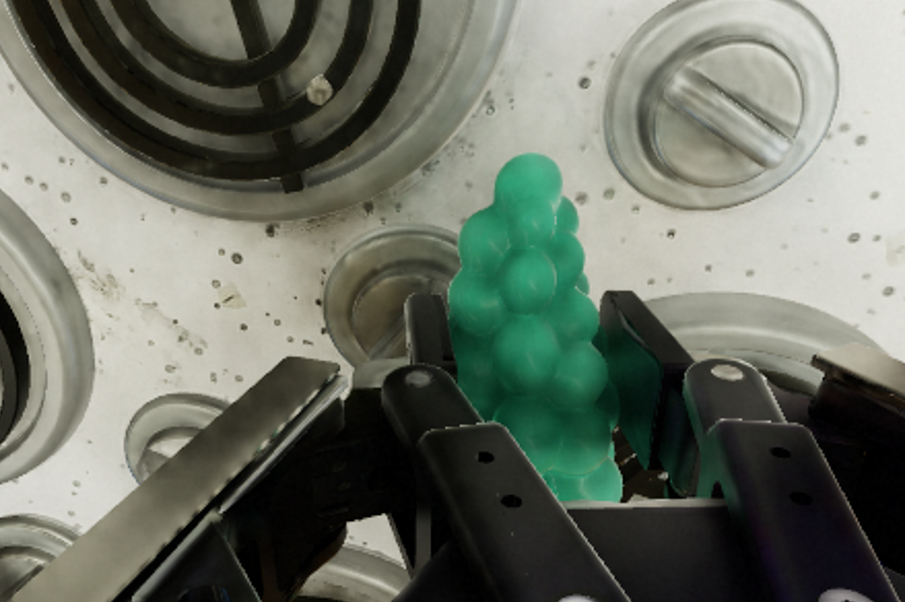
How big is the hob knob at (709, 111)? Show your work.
Real size ~ 3.4 cm
Opposite edges: (649, 111), (803, 111)
Size in pixels = 803 - 649 = 154 px
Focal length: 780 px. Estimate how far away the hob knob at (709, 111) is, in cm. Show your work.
Depth = focal length * real size / size in pixels = 780 * 3.4 / 154 = 17.2 cm
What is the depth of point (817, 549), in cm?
8.1
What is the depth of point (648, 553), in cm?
9.0
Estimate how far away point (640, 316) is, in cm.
15.1
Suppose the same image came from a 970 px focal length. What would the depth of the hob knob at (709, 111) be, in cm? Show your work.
Depth = focal length * real size / size in pixels = 970 * 3.4 / 154 = 21.4 cm
